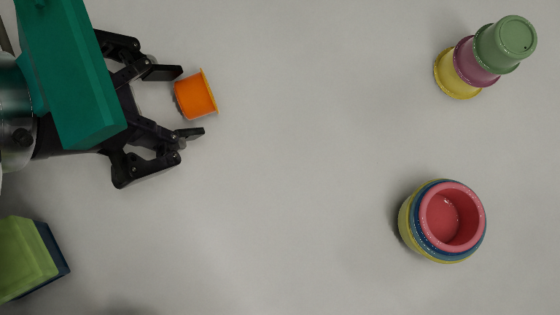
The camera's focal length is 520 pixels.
[INFO] lens-to-green stacking cup at (512, 40) distance: 19.8in
[INFO] viewer distance to the multicolour stacked cups at (407, 233): 20.6in
[INFO] the surface at (364, 83) depth value: 23.3in
[INFO] range to the red stacking cup at (445, 219): 21.7in
[INFO] camera depth of the surface at (196, 213): 21.1in
